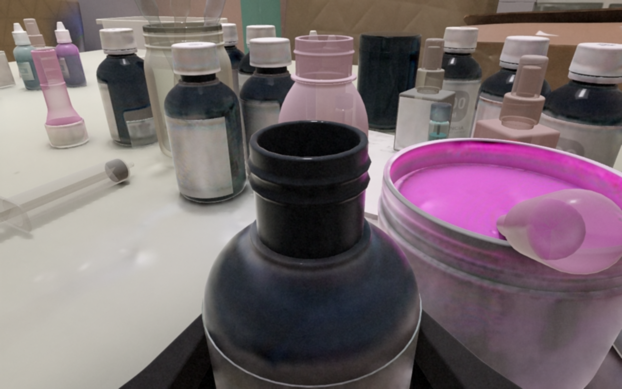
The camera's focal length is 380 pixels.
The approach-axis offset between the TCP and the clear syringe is 11.7 cm.
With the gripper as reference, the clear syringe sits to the left.
